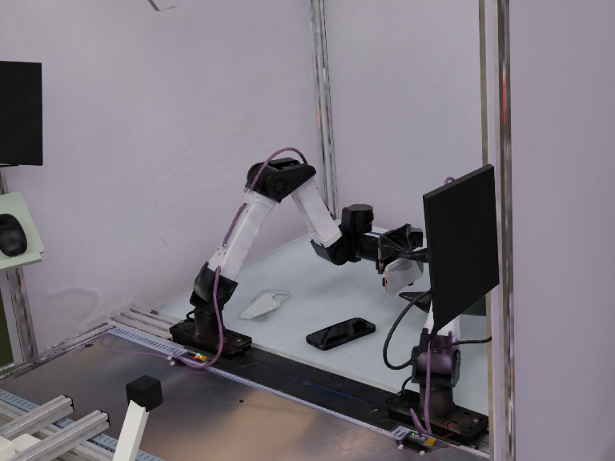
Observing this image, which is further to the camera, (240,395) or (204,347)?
(204,347)

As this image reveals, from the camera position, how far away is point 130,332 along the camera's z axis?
2730mm

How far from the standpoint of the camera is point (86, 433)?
7.338 ft

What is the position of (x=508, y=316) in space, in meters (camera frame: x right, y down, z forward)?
(0.292, 0.125, 1.723)

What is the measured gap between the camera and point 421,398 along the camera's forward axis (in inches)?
87.59

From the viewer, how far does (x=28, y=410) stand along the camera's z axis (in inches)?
93.42

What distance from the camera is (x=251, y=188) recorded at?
2.58m

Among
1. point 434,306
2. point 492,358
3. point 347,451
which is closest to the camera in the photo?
point 434,306

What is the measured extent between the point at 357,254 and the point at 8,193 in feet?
2.62

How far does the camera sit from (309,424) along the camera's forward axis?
2.30 meters

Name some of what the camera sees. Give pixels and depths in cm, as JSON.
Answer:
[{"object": "black phone case", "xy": [334, 345], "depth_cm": 258.2}, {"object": "clear phone case", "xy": [258, 309], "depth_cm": 279.5}]

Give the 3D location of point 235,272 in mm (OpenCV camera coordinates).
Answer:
(-156, 91, 2586)

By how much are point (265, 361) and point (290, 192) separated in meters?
0.37

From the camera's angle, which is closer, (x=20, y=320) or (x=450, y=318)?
(x=450, y=318)

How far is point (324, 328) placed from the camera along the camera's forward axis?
265.3 cm

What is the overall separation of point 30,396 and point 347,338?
2.245ft

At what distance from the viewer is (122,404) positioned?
2.43 metres

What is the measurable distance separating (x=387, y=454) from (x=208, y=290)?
0.60m
